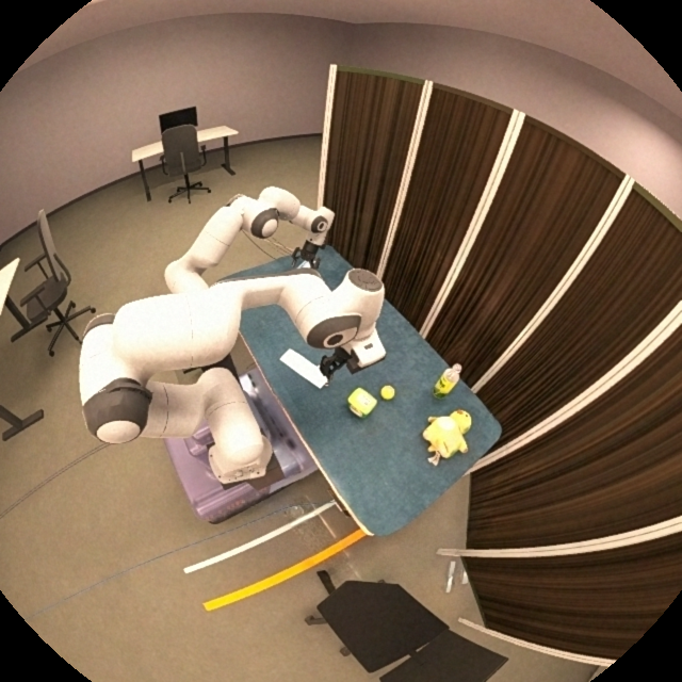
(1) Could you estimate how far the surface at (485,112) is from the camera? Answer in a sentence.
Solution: The z-distance from the camera to the surface at (485,112) is 845 mm.
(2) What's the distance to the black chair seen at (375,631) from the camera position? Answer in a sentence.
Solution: Measured from the camera, the black chair seen at (375,631) is 745 mm away.
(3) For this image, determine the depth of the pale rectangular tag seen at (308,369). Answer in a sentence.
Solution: From the viewpoint of this photo, the pale rectangular tag seen at (308,369) is 1143 mm away.
